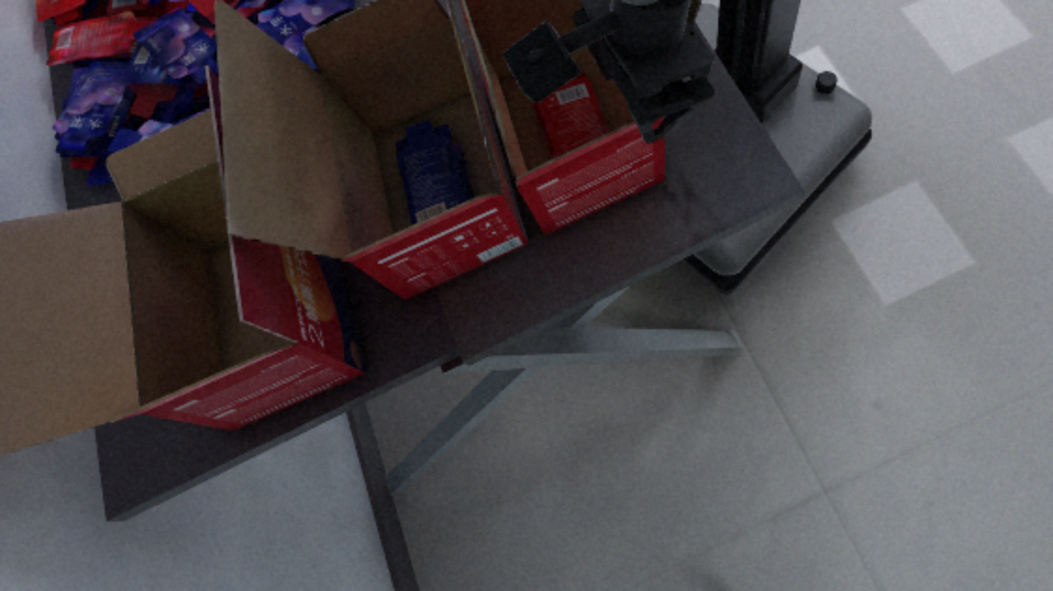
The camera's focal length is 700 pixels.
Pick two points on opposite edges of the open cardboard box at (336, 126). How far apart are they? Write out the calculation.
Physical size ≈ 20.9 cm
Edge pixels: (224, 164), (480, 80)
Apparent size = √((480 − 224)² + (164 − 80)²) = 269 px
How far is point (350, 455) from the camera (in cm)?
133.7
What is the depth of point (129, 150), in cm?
68.1
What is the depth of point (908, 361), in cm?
138.9
